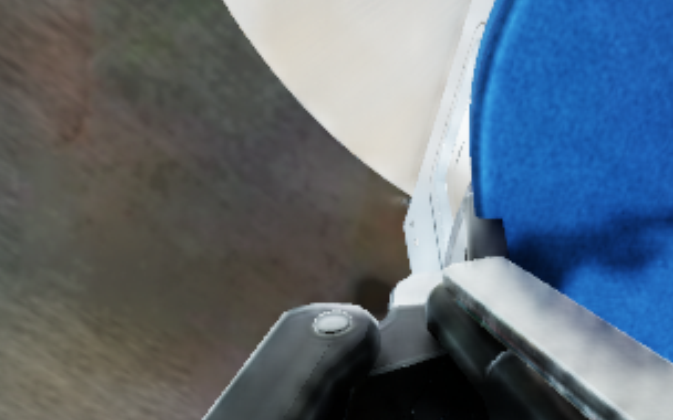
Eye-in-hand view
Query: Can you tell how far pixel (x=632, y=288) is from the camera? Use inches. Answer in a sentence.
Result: It's roughly 5.7 inches from the lens.
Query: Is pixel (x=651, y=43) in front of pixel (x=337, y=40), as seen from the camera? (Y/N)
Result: Y.
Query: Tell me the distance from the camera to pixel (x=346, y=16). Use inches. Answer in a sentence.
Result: It's about 27.7 inches away.
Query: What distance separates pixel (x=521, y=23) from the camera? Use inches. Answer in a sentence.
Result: It's roughly 5.1 inches from the lens.
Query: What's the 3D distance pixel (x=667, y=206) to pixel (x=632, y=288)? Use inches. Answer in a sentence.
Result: I get 0.7 inches.
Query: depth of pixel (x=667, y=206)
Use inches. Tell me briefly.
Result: Somewhere near 5.4 inches.
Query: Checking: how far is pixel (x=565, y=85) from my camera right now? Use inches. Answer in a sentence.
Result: Its depth is about 5.2 inches.
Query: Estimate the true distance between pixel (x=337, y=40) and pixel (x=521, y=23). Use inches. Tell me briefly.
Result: Looks like 23.4 inches.
